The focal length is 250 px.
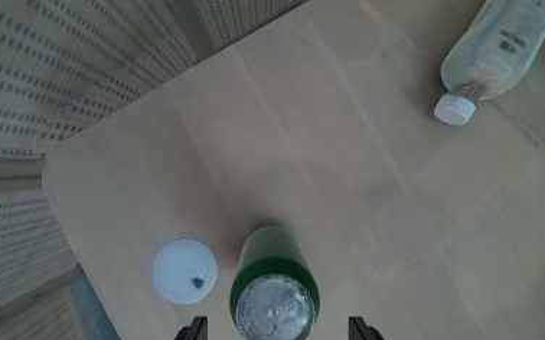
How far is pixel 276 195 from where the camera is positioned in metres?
0.282

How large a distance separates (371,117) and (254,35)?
16.0 cm

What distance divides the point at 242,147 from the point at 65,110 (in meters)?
0.405

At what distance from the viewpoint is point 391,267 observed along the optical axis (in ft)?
0.944

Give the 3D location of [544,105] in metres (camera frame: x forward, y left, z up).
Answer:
(0.287, -0.304, 0.073)

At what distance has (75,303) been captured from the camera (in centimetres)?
95.0

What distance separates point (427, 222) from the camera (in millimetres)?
287

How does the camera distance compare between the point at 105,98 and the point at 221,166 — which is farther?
the point at 105,98

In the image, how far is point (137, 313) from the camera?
11.08 inches

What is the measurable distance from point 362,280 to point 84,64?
22.42 inches

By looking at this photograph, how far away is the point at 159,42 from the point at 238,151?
0.522 m

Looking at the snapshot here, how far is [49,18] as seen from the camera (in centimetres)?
35.4

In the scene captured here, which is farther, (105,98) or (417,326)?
(105,98)

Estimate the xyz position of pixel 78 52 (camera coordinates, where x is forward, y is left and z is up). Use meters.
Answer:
(0.424, 0.340, 0.207)

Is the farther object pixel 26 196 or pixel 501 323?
pixel 26 196

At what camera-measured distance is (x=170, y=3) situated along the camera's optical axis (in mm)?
585

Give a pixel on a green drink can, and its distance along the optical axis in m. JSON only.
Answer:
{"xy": [286, 298], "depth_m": 0.173}

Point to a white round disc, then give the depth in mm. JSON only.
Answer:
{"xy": [193, 275], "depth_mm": 279}

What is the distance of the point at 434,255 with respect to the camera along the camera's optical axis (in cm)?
28.9
